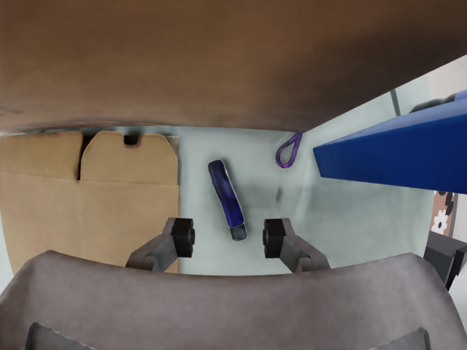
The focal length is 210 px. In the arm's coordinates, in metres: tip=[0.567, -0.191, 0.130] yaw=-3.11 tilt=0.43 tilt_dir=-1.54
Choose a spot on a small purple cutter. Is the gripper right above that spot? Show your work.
Small purple cutter: pixel (236, 222)
Spot straight below the gripper: (230, 203)
Gap right in the image ≈ 0.006 m
Gap up in the image ≈ -0.018 m
Image right, in the arm's axes = (cos(yaw), sin(yaw)) = (cos(-3.11), sin(-3.11)) = (-1.000, -0.032)
Image up, in the arm's axes = (-sin(yaw), cos(yaw)) = (0.032, -1.000)
Move = gap right × image right + gap up × image up = 0.006 × (-1.000, -0.032) + (-0.018) × (0.032, -1.000) = (-0.007, 0.018) m
New position = tip + move = (0.567, -0.191) + (-0.007, 0.018) = (0.560, -0.173) m
Distance to move = √((-0.007)² + 0.018²) = 0.019 m
Lined up (within 0.02 m)? 0.019 < 0.02, so yes
